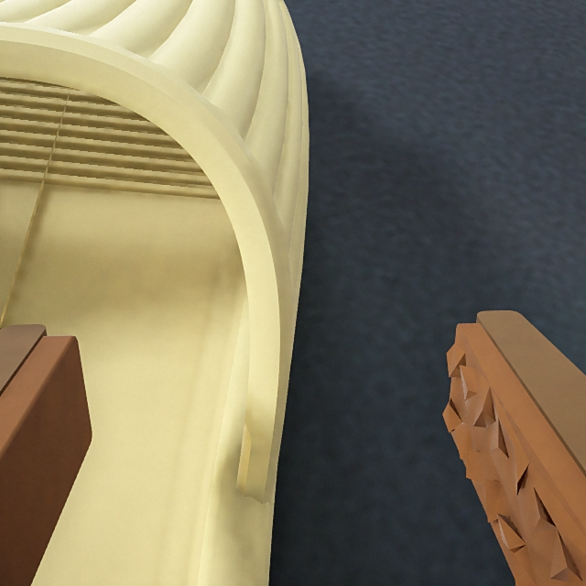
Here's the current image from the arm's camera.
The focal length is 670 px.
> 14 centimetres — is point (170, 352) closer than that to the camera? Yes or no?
yes
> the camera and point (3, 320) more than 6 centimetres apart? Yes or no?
yes
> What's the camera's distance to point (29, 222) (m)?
0.126 metres
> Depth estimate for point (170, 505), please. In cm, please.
9.3 centimetres
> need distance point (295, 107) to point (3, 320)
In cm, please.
6.0 centimetres
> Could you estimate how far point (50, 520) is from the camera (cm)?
5.6 centimetres
